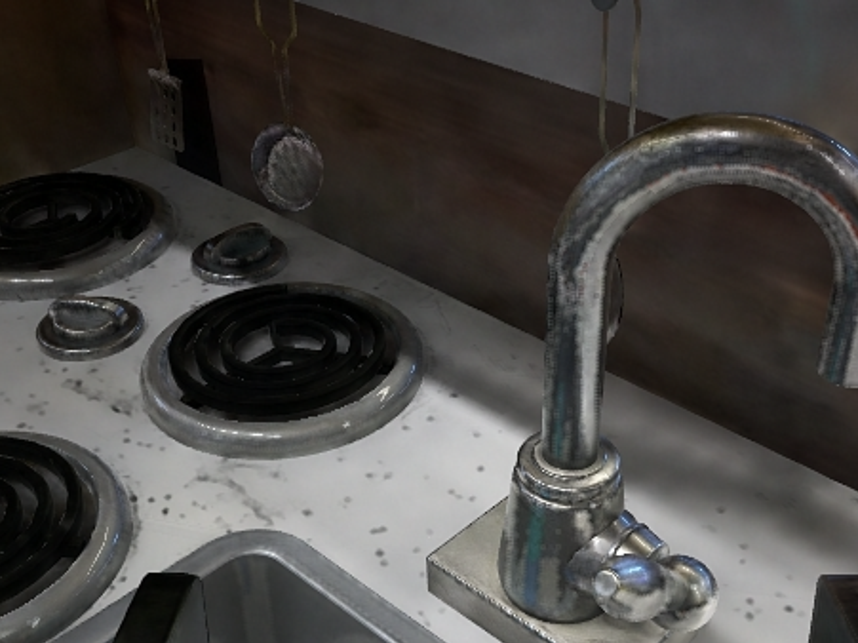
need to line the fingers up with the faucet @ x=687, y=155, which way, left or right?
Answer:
right
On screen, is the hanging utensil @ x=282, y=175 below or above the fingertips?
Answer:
above
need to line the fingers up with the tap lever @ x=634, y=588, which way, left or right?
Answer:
right
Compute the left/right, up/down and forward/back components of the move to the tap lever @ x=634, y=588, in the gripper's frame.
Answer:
3.9 cm to the right, 8.8 cm down, 11.4 cm forward
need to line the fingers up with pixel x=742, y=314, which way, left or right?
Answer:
right
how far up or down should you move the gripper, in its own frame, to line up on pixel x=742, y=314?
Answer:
7.7 cm down
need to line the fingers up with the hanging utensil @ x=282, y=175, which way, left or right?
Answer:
left
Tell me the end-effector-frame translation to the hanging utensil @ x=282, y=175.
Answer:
10.2 cm to the left, 4.7 cm down, 39.7 cm forward
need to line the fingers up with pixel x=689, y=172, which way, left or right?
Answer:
right
